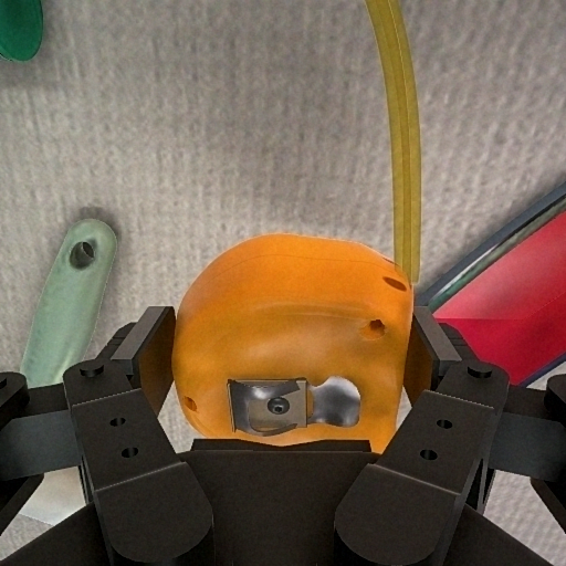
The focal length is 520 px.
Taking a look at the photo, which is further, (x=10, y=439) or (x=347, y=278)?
(x=347, y=278)

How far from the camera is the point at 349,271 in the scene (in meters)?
0.128

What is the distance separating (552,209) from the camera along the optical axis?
22.0 centimetres

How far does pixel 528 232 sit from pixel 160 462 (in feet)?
0.663

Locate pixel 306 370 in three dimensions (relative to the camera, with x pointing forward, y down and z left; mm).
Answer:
(129, 22, -6)

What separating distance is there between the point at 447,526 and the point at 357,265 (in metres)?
0.076

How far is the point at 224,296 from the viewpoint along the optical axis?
12.7 cm

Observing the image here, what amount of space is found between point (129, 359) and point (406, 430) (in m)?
0.066

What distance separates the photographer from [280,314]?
123mm

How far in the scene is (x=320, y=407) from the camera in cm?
13.6

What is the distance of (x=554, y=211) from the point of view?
0.722 ft

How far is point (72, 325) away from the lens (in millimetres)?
243

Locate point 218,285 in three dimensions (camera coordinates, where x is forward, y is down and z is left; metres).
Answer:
(0.133, 0.001, 0.017)

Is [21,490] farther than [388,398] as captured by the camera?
No

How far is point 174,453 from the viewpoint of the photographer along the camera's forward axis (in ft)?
0.251

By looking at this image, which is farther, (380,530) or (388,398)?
(388,398)

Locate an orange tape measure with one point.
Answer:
(313, 370)

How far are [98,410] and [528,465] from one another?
85 mm
